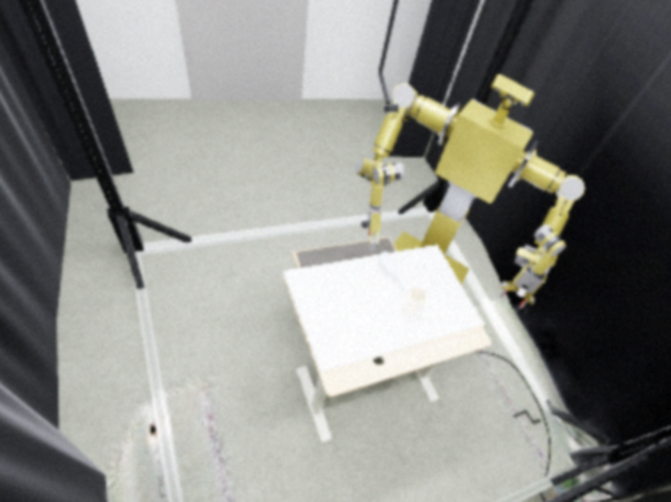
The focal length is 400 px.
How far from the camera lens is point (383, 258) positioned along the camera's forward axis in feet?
6.096

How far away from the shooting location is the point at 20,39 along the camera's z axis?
230.6cm

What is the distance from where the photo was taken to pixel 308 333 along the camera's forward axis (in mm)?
1600

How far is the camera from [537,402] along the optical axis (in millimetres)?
2223

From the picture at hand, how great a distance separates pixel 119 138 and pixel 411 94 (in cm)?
192.2

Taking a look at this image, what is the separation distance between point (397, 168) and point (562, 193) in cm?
70.1

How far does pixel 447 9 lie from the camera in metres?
2.809

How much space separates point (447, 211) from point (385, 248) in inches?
17.35

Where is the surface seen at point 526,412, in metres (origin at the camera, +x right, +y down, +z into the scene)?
(1.185, 0.982, 2.178)

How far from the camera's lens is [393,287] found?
1.816 metres

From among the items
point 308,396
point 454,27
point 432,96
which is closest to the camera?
point 308,396

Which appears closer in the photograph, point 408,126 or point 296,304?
point 296,304

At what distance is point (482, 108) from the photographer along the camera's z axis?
1.729m

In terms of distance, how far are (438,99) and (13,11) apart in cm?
248.2

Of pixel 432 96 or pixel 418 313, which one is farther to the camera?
pixel 432 96

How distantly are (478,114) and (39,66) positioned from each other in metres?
2.174

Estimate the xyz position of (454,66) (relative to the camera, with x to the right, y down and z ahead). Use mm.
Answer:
(919, -1333, 3111)

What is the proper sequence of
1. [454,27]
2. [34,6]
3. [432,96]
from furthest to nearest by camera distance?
[432,96]
[454,27]
[34,6]

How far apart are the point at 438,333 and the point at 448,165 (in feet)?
2.466

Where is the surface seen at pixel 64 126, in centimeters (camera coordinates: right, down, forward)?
(-146.6, -65.9, 265.1)

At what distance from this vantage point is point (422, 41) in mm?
2926

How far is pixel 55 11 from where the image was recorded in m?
2.297

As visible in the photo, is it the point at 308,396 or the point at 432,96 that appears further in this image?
the point at 432,96
